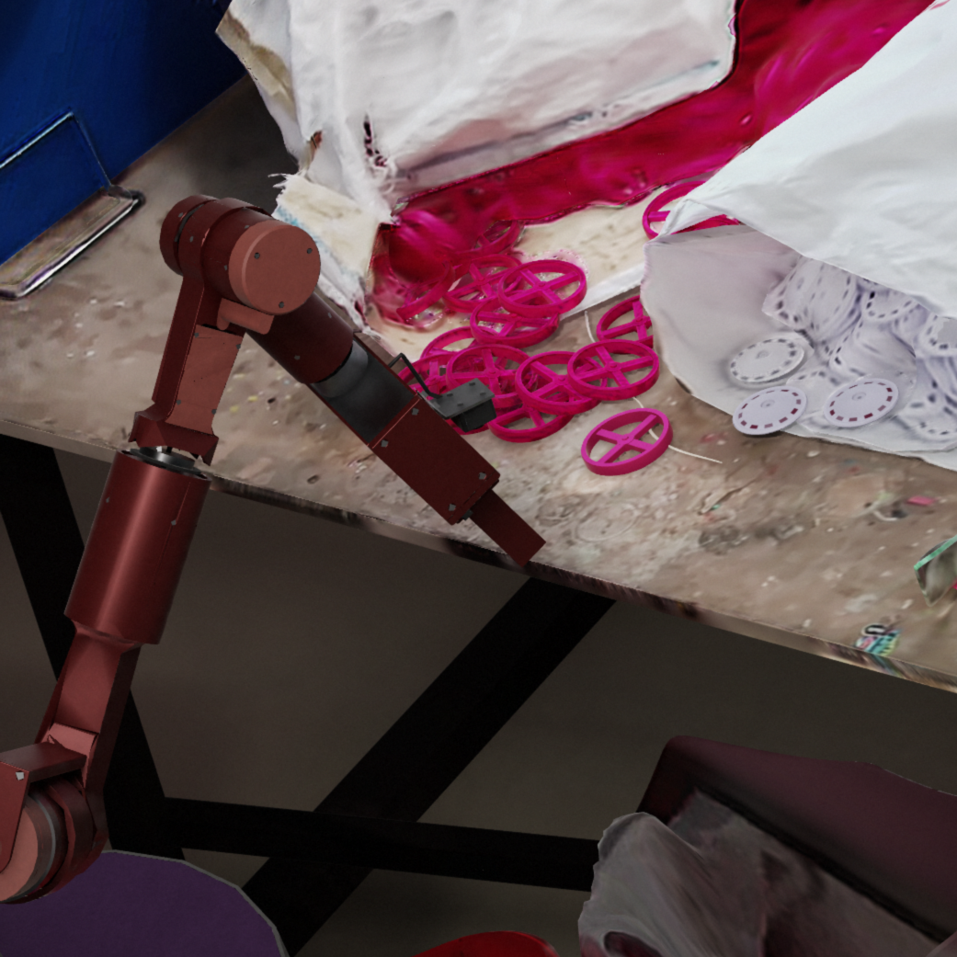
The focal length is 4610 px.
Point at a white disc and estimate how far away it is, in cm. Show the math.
Location: (779, 413)
Opposite edges: (732, 422), (807, 398)
Size in the image = sqrt((807 - 732)**2 + (422 - 398)**2) = 79 px
Actual size ~ 5.3 cm
Depth = focal length * actual size / size in the image = 4610 * 5.3 / 79 = 309.3 cm
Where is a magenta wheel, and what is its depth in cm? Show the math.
Location: (646, 455)
Opposite edges: (583, 460), (670, 423)
Size in the image = sqrt((670 - 583)**2 + (460 - 423)**2) = 95 px
Actual size ~ 6.4 cm
Depth = focal length * actual size / size in the image = 4610 * 6.4 / 95 = 310.6 cm
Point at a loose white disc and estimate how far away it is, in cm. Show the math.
Location: (785, 356)
Opposite edges: (730, 372), (803, 348)
Size in the image = sqrt((803 - 730)**2 + (372 - 348)**2) = 77 px
Actual size ~ 5.2 cm
Depth = focal length * actual size / size in the image = 4610 * 5.2 / 77 = 311.3 cm
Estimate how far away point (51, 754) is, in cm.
268.9
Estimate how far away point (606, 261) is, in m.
3.319
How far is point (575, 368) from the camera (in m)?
3.212
